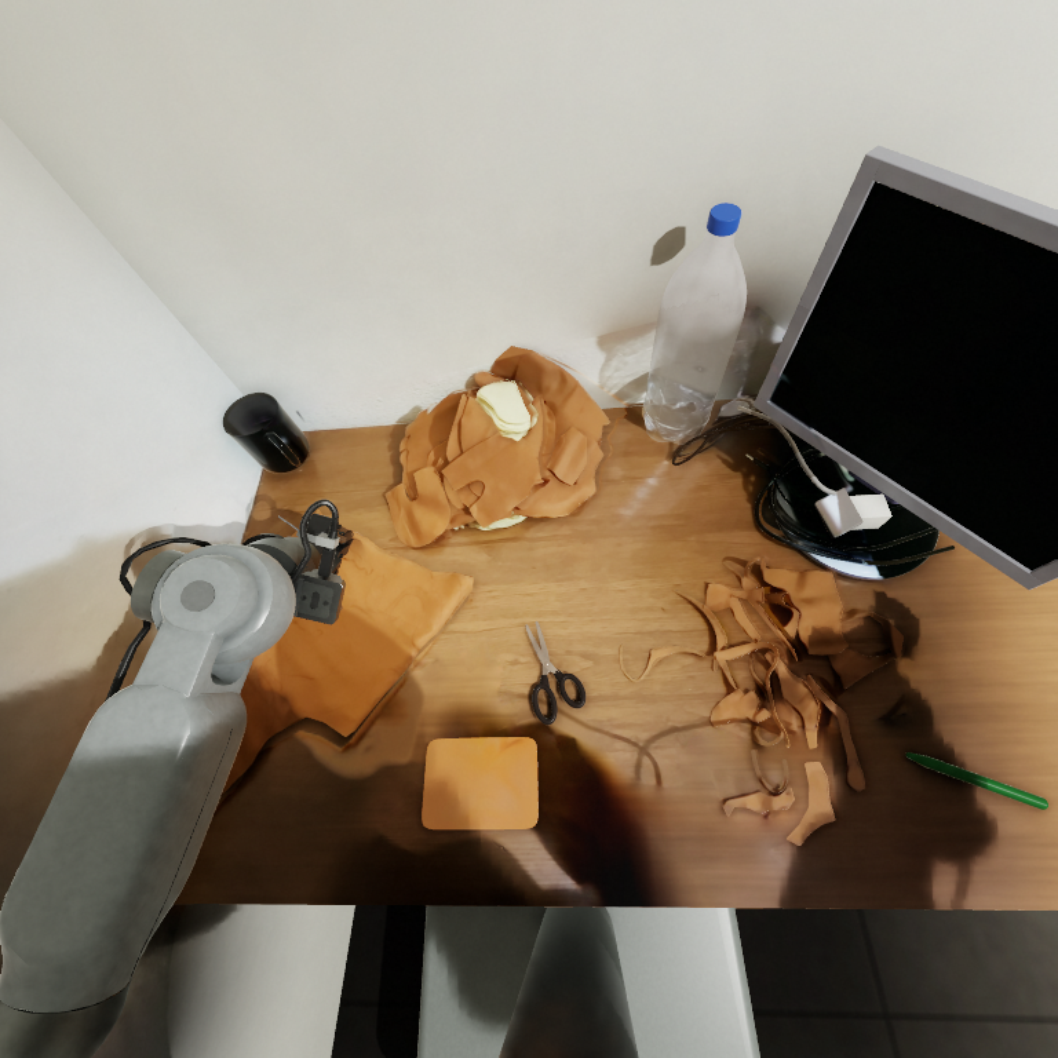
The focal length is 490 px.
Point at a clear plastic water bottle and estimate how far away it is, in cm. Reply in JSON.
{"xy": [719, 296], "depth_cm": 53.2}
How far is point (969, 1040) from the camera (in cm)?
95.0
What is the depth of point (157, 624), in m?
0.36
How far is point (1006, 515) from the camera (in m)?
0.52
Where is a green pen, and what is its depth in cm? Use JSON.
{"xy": [1011, 791], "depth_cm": 50.7}
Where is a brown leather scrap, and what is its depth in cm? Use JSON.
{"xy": [856, 784], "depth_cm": 52.9}
